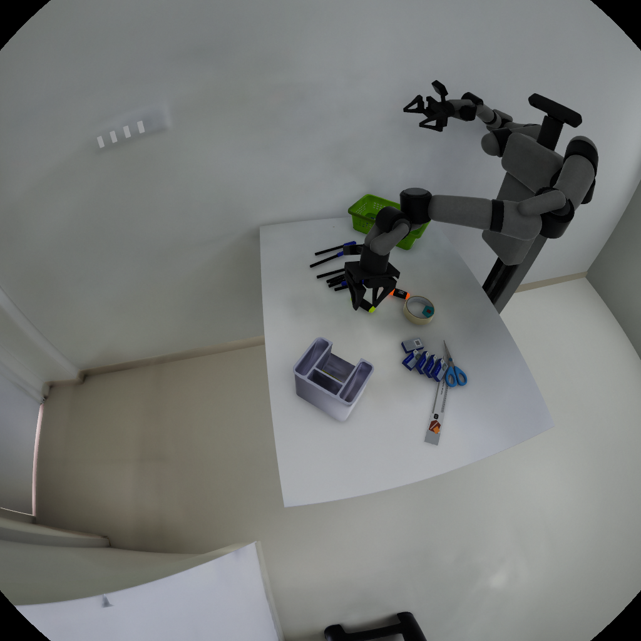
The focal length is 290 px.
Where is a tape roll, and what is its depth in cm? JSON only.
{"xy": [420, 307], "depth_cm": 74.9}
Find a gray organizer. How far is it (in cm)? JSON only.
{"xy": [322, 375], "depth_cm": 55.7}
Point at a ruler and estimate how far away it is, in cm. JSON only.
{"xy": [432, 430], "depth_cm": 56.8}
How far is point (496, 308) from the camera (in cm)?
108.7
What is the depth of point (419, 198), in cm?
47.9
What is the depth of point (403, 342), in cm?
69.8
